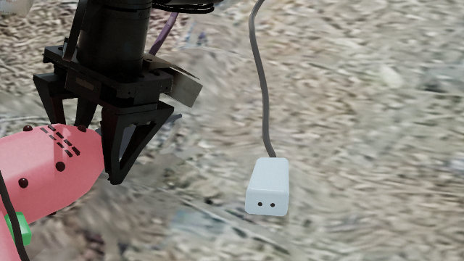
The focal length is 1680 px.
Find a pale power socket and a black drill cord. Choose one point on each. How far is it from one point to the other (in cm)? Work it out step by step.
Pale power socket: at (264, 186), depth ≈ 145.7 cm
Black drill cord: at (9, 209), depth ≈ 128.9 cm
Offset in the image plane ≈ 19.9 cm
Depth offset = 145.7 - 128.9 = 16.8 cm
Distance = sqrt(offset in the image plane^2 + depth offset^2) = sqrt(19.9^2 + 16.8^2) = 26.0 cm
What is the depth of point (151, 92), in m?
1.426
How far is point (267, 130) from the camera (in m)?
1.567
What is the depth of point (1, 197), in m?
1.356
